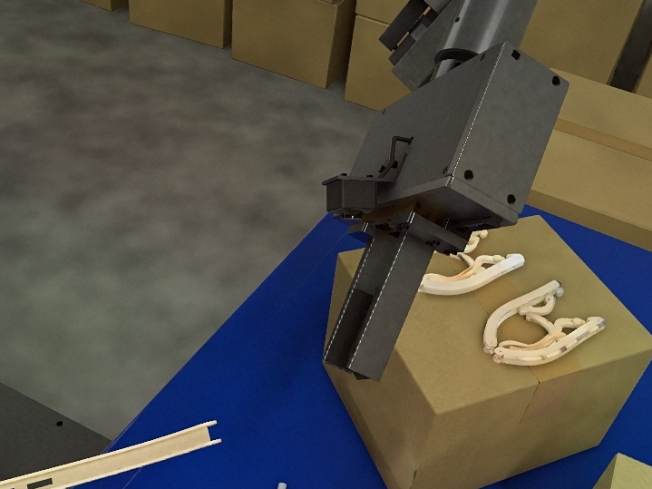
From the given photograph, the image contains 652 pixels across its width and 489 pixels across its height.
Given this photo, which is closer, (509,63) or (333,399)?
(509,63)

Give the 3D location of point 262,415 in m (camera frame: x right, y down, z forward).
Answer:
(-0.067, 0.181, 0.765)

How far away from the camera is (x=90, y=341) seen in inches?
70.41

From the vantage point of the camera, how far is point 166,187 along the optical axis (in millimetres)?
2286

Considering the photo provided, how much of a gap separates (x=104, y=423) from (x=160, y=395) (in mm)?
925

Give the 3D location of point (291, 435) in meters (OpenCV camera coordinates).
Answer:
(-0.036, 0.198, 0.751)

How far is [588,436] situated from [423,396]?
0.855 ft

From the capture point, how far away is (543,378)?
62.2 centimetres

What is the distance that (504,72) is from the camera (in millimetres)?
364

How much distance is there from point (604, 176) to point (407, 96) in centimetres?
101.2

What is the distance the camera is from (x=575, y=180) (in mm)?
1340

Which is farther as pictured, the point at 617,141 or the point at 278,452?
the point at 617,141

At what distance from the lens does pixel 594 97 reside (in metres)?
1.606

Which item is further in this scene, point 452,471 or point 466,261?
point 466,261

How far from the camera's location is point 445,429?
1.987 ft

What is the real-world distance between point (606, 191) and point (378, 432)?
32.38 inches

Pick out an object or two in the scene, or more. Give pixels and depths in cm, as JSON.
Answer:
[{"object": "folded hanger", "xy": [541, 353], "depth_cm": 63.0}]

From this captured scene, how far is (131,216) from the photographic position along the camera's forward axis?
2162 mm
